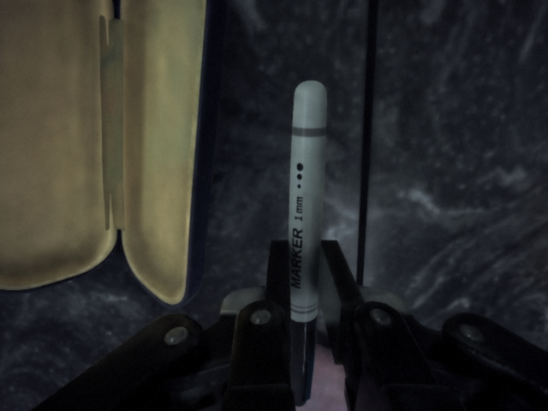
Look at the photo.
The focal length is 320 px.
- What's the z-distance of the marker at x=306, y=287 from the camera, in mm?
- ~116 mm
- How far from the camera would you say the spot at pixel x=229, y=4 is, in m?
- ~0.148 m
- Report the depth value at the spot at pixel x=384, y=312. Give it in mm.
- ~75 mm
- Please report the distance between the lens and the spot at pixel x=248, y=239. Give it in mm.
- ~191 mm
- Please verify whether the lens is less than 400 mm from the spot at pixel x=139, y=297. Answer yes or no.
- yes
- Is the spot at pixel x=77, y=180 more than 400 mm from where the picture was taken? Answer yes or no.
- no
